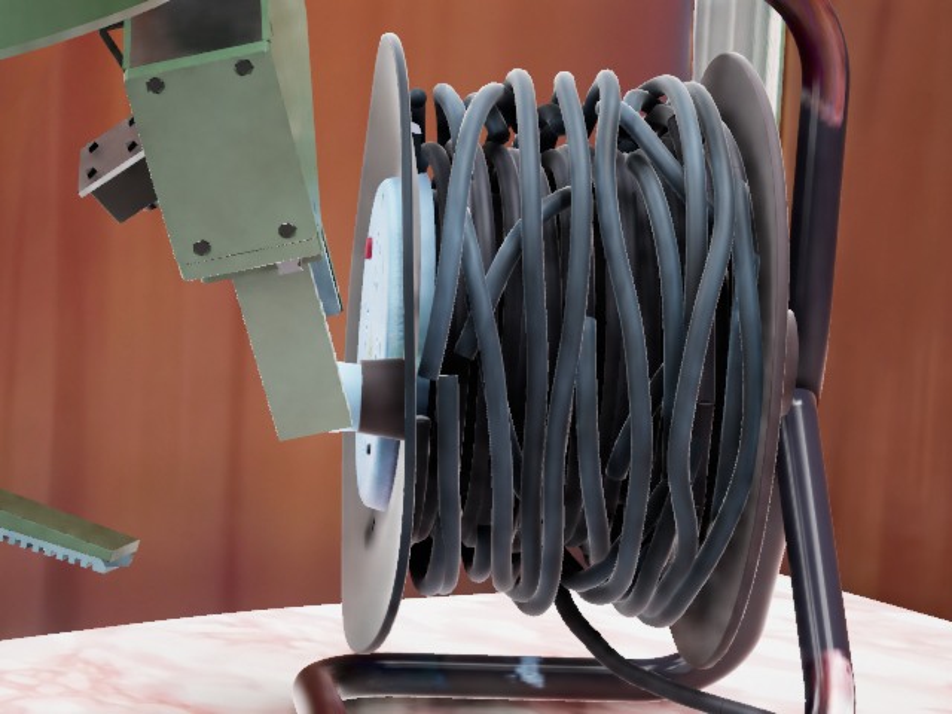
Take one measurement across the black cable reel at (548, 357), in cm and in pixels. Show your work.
Actual span ≈ 18.6 cm
Edges: (343, 357), (826, 357)
Apparent span = 826 - 343 = 483 px
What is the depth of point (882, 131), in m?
1.538
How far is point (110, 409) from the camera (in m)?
1.431
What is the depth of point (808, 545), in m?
1.098
